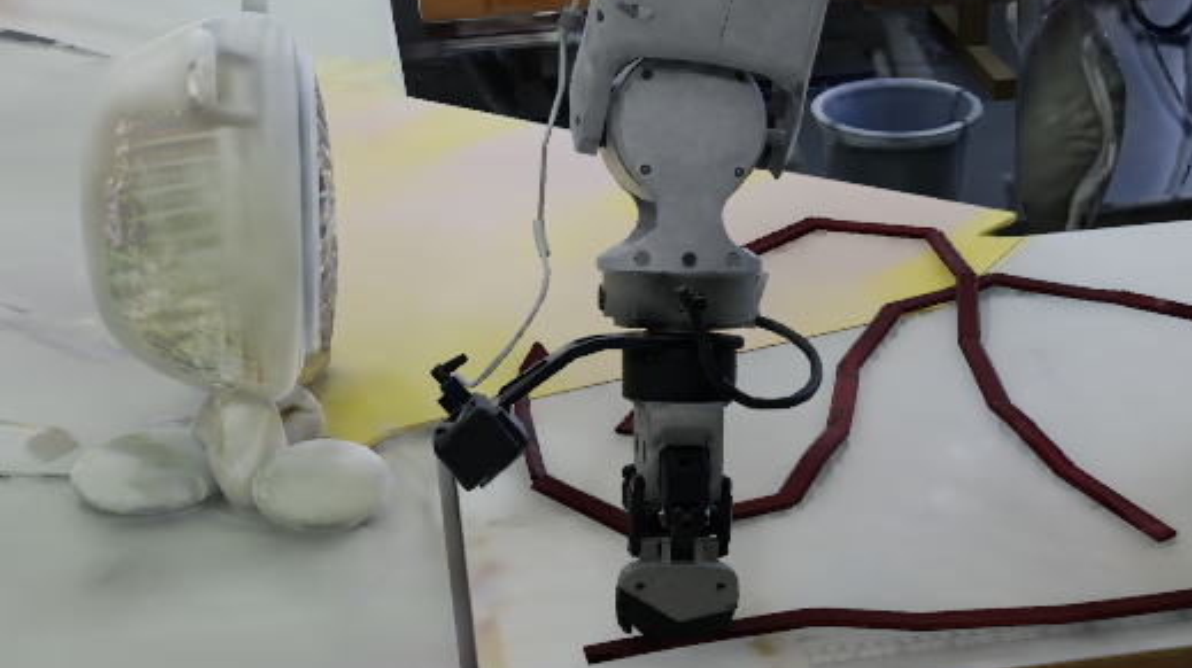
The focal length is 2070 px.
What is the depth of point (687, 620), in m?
1.036
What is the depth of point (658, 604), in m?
1.026
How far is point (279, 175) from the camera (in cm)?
111.5
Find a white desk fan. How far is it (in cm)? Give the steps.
Location: (249, 118)
Opposite edges: (82, 240), (337, 247)
Span in pixels = sqrt((337 - 82)^2 + (247 - 240)^2) = 255 px
Real span: about 13.9 cm
Distance from the camera = focal length * real span / span in pixels = 2070 * 13.9 / 255 = 112.8 cm
